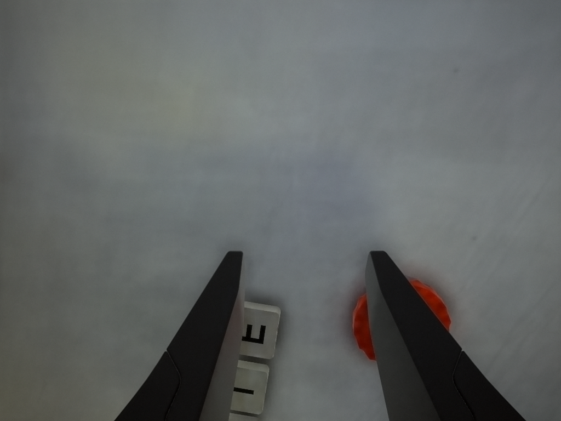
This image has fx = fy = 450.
* **point column 33, row 252 range from camera (centimeters):** 16.0
* **point column 149, row 117 z-depth (centimeters):** 14.3
* **point column 86, row 406 distance to camera (centimeters):** 17.8
* **point column 99, row 415 or point column 274, row 191 nearer camera:** point column 274, row 191
